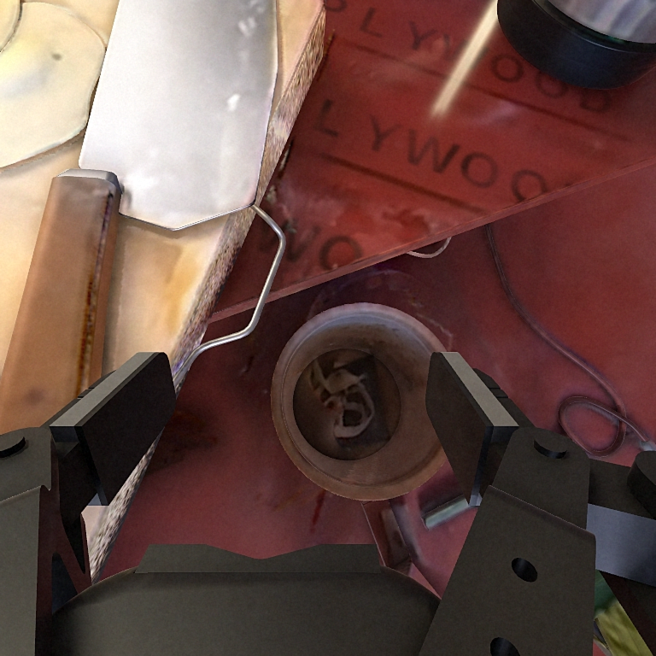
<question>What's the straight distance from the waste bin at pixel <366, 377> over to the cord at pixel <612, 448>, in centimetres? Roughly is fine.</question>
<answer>around 47cm</answer>
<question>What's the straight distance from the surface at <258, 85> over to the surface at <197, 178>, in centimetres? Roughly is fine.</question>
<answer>around 7cm</answer>
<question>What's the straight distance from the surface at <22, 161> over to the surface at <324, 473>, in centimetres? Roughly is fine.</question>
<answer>around 34cm</answer>
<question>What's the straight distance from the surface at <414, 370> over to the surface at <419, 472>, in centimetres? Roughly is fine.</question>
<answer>around 14cm</answer>
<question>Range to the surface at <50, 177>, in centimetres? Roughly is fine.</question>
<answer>around 17cm</answer>
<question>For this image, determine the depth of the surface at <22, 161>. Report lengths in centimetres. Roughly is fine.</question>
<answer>around 17cm</answer>
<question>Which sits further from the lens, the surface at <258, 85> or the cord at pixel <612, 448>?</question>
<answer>the cord at pixel <612, 448></answer>
